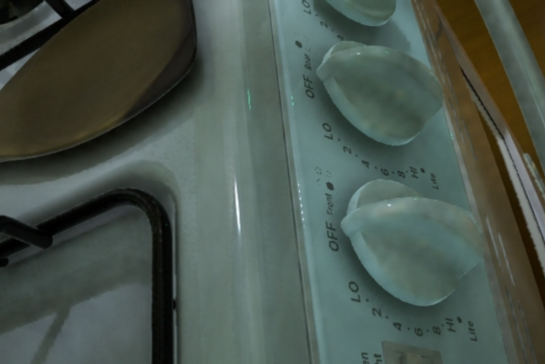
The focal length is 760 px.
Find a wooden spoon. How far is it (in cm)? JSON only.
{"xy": [91, 67], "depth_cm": 31.3}
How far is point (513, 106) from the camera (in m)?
1.325
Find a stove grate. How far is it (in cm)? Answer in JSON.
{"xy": [164, 292], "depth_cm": 24.4}
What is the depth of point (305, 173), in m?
0.276
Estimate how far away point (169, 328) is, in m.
0.238
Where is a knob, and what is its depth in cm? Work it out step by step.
Pixel: (381, 76)
Edge pixels: (334, 45), (423, 125)
Size in the image = √((423 − 334)² + (125 − 45)²) = 120 px
Physical size ≈ 5.0 cm
Depth = focal length × physical size ÷ size in the image = 760 × 5.0 ÷ 120 = 31.7 cm
